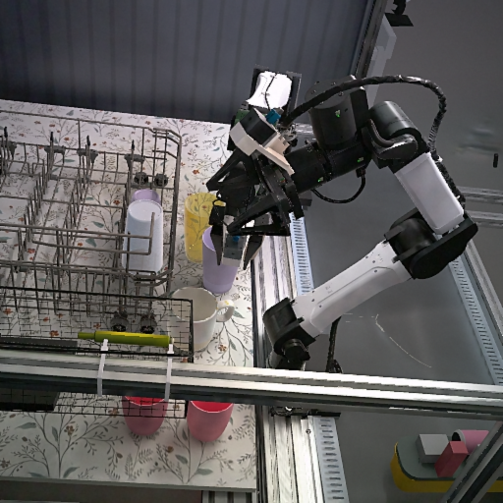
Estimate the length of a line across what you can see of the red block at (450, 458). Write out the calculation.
Actual size ≈ 3.0 cm
Edges: (442, 453), (459, 464)
Apparent size = √((459 - 442)² + (464 - 453)²) = 20 px
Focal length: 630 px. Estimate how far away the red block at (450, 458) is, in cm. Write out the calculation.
Distance from the camera = focal length × actual size / apparent size = 630 × 3.0 / 20 = 94.5 cm
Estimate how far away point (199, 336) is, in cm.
114.3
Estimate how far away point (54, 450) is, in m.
0.997
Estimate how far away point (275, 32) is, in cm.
167.6
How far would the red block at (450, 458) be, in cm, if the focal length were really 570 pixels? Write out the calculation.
Distance from the camera = focal length × actual size / apparent size = 570 × 3.0 / 20 = 85.5 cm
